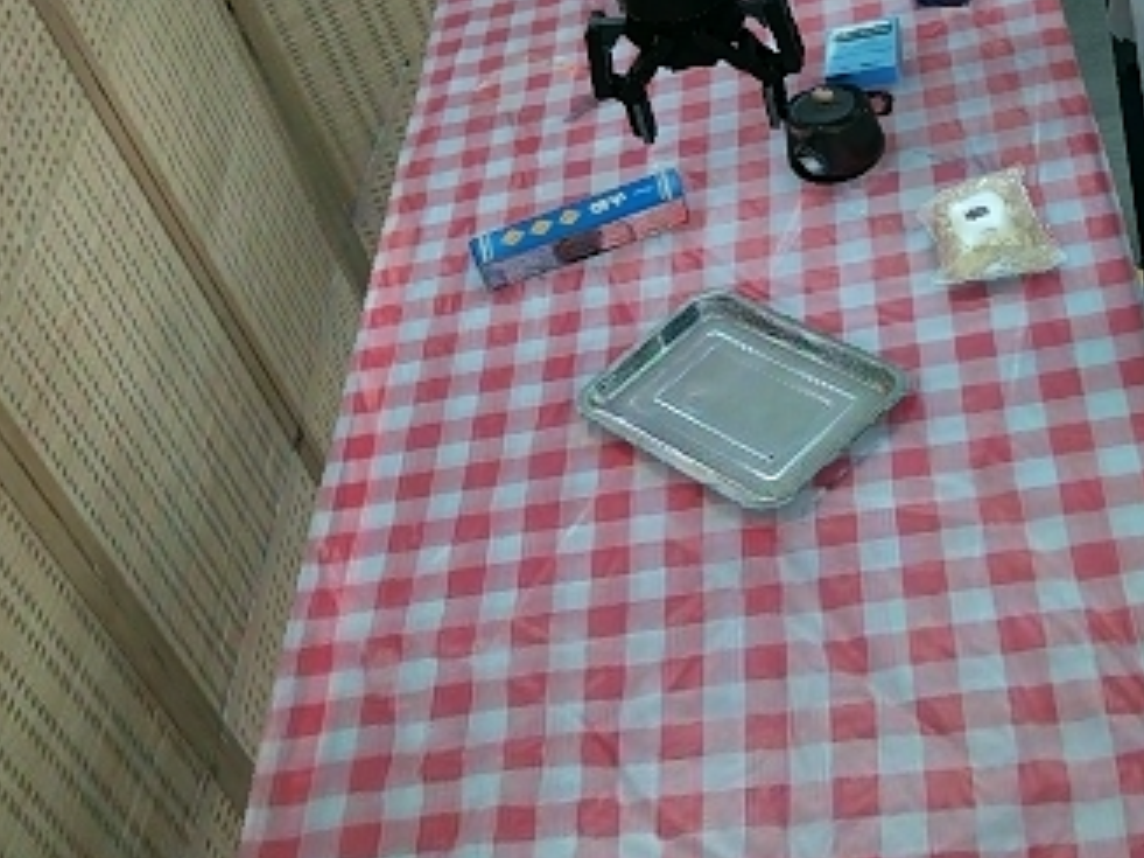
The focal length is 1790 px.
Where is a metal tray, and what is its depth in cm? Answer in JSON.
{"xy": [834, 397], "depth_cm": 149.9}
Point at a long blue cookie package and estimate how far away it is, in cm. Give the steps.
Position in the image: (558, 250)
Opposite edges: (465, 271), (692, 191)
Span in the image = √((692 - 465)² + (271 - 191)²) = 241 px
True span ≈ 23.7 cm
Distance = focal length × true span / span in the image = 1790 × 23.7 / 241 = 176.0 cm
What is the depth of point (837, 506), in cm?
141.0
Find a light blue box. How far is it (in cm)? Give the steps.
Position in the image: (851, 47)
Opposite edges: (825, 52), (901, 52)
Span in the image = 901 - 825 = 76 px
True span ≈ 8.0 cm
Distance = focal length × true span / span in the image = 1790 × 8.0 / 76 = 188.4 cm
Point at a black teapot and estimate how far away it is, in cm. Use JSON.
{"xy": [841, 162], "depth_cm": 170.2}
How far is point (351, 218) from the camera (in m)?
2.710
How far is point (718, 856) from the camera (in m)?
1.205
